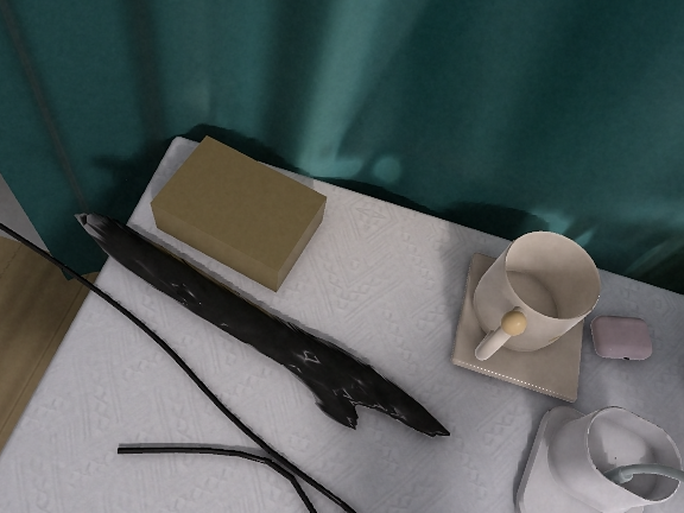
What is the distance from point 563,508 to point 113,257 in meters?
0.530

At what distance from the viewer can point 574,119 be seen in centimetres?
56.1

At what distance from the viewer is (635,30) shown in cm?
47.2

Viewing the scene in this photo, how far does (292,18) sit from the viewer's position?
23.12 inches

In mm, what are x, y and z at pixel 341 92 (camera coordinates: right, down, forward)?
(-1, -173, 623)

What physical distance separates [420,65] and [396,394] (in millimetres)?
343

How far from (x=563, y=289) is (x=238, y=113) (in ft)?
1.479

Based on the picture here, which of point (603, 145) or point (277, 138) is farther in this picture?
point (277, 138)

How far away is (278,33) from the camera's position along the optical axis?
626 millimetres

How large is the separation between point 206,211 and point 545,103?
36.0 centimetres

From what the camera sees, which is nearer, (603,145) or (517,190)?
(603,145)

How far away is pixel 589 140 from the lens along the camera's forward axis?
57.2 centimetres

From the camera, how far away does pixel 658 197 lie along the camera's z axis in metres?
0.606

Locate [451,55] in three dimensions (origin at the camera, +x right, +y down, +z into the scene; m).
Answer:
(0.109, -0.201, 0.595)

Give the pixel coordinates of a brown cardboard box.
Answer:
[278, 225]

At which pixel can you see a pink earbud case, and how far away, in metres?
[625, 334], 0.670 metres

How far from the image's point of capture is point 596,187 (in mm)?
617

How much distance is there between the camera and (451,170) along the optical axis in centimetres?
70.4

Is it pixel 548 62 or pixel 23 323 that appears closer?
pixel 548 62
